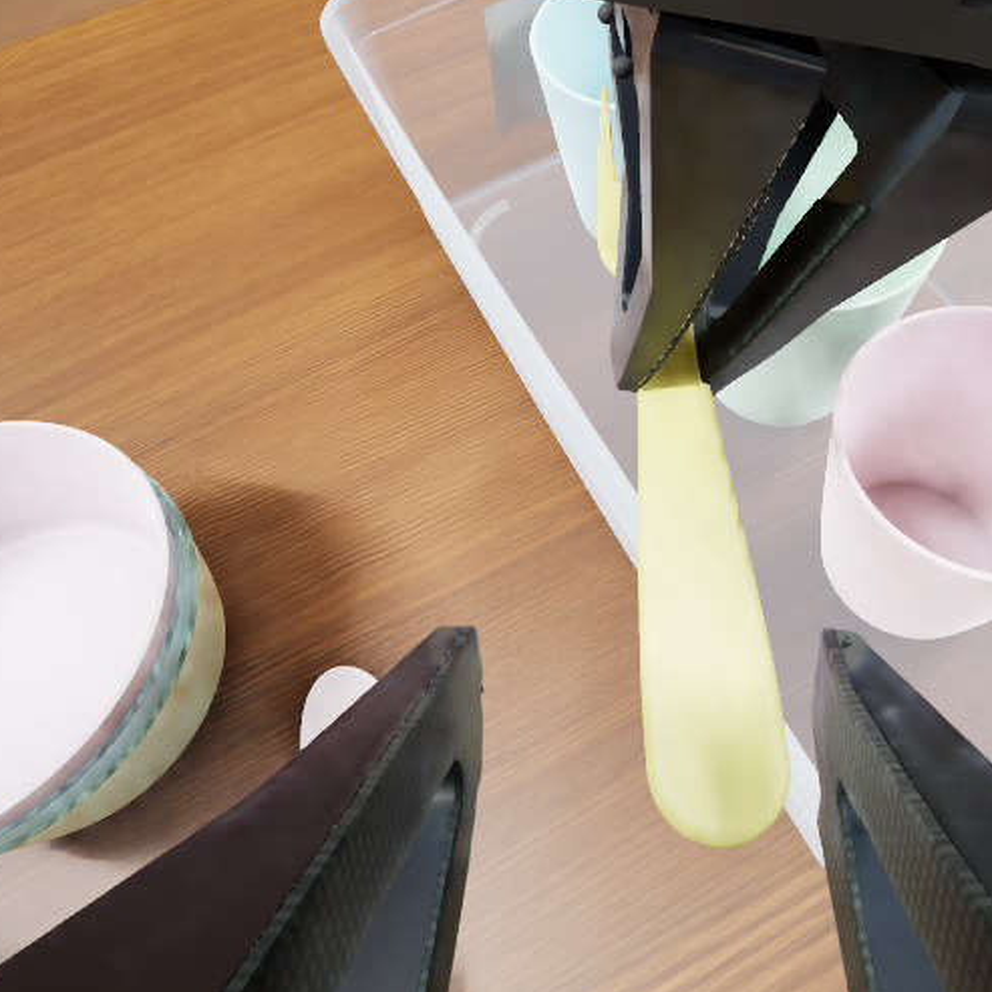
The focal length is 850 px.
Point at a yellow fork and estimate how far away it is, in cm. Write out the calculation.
Pixel: (689, 715)
Endpoints: (640, 596), (754, 579)
Size in the image = sqrt((754 - 640)^2 + (596 - 579)^2) = 115 px
Real size ≈ 1.9 cm
Depth = focal length * real size / size in the image = 850 * 1.9 / 115 = 14.0 cm
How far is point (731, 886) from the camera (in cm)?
23.9
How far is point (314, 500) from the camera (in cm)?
30.4
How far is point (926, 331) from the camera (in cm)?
22.6
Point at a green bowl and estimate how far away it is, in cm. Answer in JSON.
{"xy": [149, 765], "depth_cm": 23.8}
